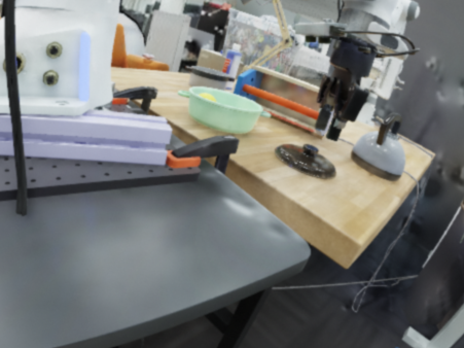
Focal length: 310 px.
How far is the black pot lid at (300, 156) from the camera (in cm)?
57.2
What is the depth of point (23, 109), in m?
0.257
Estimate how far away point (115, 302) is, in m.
0.180
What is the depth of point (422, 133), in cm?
195.7
